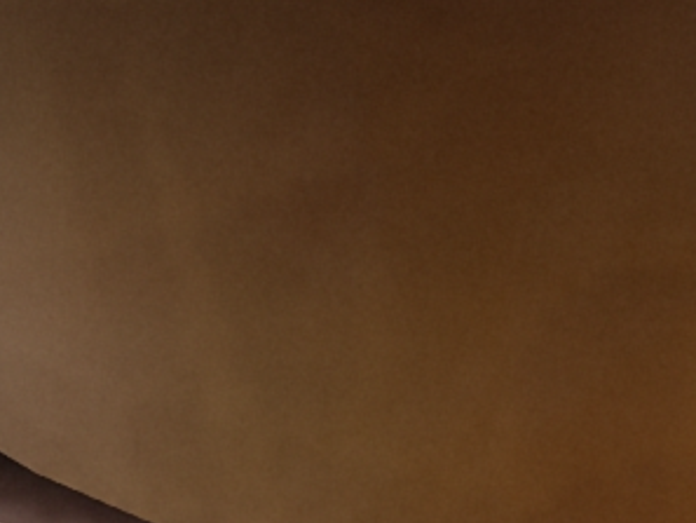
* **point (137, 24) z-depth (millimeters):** 75
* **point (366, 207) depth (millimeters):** 78
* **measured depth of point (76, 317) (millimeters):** 81
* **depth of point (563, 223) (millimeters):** 78
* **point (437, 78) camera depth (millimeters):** 75
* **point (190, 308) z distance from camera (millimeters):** 81
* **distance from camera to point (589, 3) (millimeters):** 73
